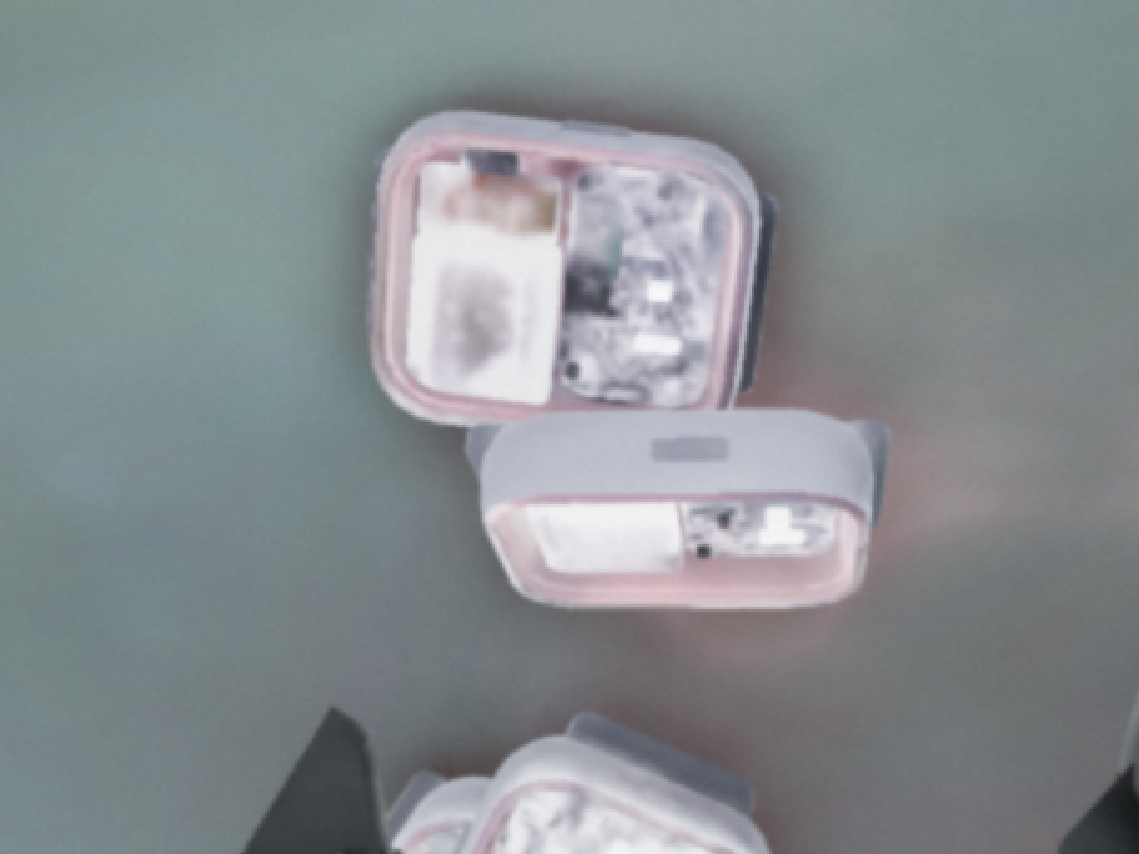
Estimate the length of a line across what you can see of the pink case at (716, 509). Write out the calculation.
True span ~ 4.5 cm
Edge pixels: (482, 509), (881, 509)
Span in the image = 881 - 482 = 399 px
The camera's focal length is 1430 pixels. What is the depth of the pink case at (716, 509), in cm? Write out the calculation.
Distance from the camera = focal length * true span / span in the image = 1430 * 4.5 / 399 = 16.1 cm
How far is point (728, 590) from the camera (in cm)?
18.7
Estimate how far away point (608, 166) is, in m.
0.172
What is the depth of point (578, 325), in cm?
17.7
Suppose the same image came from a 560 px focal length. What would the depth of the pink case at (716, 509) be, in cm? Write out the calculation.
Distance from the camera = focal length * true span / span in the image = 560 * 4.5 / 399 = 6.3 cm
